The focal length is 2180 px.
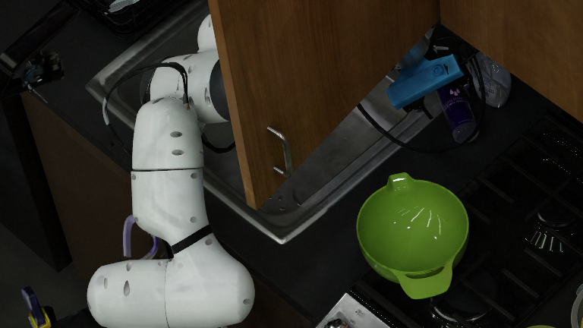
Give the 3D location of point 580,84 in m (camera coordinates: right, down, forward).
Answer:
(0.427, -0.117, 3.233)

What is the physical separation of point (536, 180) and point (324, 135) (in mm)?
559

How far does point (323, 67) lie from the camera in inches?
126.54

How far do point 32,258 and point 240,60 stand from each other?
203.1 cm

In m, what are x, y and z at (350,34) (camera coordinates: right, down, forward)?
(0.087, -0.191, 3.233)

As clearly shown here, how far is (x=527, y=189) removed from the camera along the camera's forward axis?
150.36 inches

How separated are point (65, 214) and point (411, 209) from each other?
1.110 metres

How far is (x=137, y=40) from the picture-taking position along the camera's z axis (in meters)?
4.155

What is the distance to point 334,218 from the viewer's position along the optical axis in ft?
12.679

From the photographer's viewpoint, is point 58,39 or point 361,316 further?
point 58,39

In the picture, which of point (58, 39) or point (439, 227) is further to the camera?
point (58, 39)

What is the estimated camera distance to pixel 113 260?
452.9 cm

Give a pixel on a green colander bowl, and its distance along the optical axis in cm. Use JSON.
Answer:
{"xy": [433, 238], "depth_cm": 368.1}

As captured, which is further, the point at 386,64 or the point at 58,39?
the point at 58,39

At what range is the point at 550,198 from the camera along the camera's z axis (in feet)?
12.186

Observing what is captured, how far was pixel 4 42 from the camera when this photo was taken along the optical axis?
4.185 meters

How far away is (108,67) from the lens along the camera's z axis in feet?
13.503

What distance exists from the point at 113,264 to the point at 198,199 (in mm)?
169
